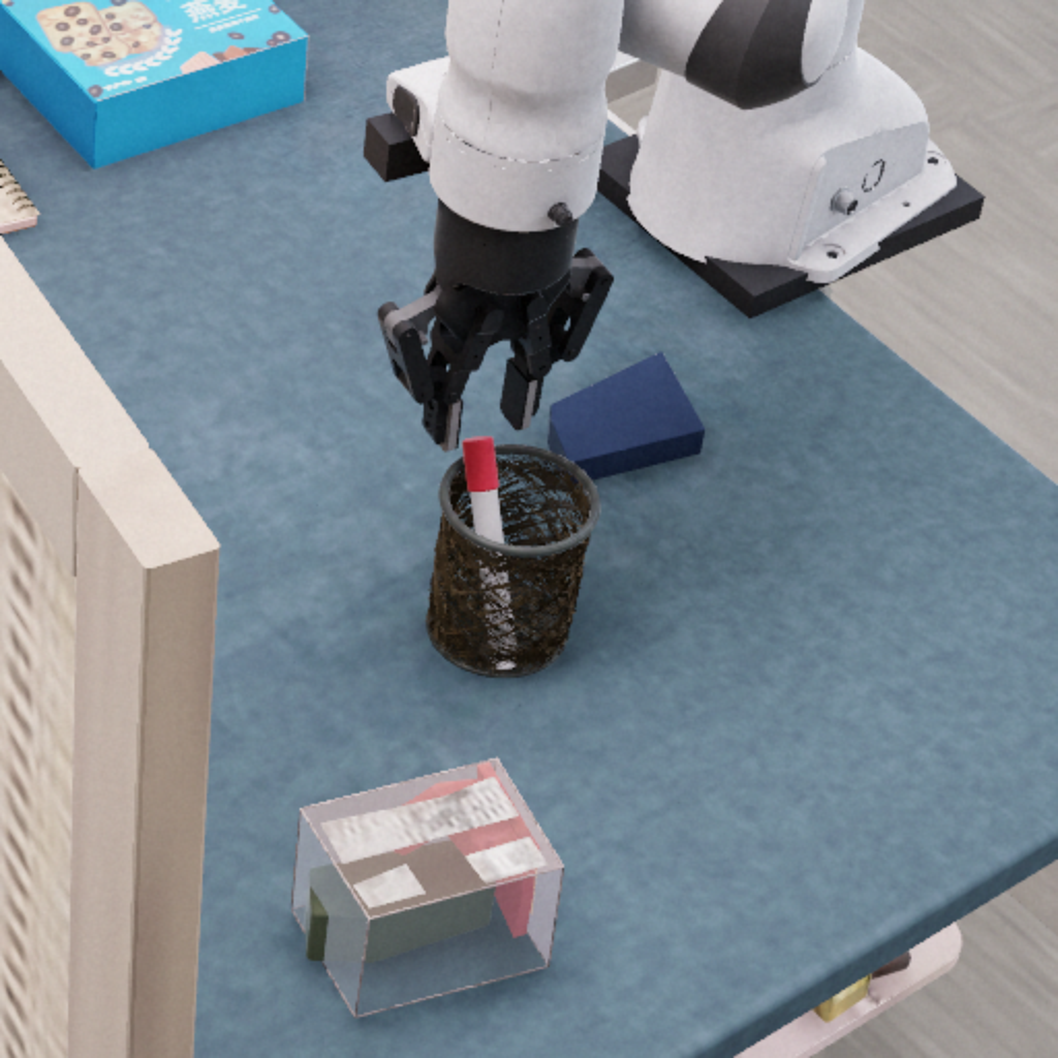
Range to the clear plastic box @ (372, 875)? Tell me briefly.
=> The clear plastic box @ (372, 875) sits 6.3 ft from the camera.
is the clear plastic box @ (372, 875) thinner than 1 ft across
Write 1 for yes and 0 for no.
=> 1
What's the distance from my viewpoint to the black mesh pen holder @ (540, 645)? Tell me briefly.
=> Looking through the camera, the black mesh pen holder @ (540, 645) is about 7.0 ft away.
